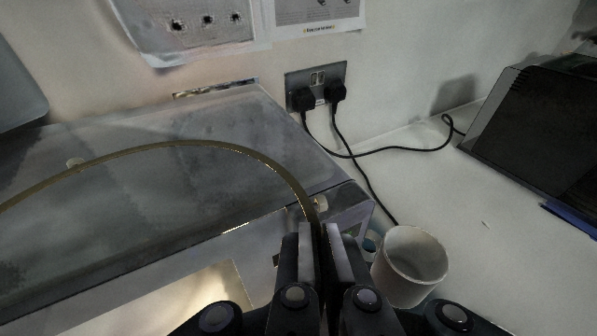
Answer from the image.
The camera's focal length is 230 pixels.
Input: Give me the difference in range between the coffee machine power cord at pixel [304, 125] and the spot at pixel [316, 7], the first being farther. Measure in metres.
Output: 0.120
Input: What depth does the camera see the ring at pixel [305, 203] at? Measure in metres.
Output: 0.123
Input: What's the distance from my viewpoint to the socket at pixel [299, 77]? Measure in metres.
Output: 0.453
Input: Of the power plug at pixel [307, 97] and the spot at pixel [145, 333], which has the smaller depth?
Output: spot at pixel [145, 333]
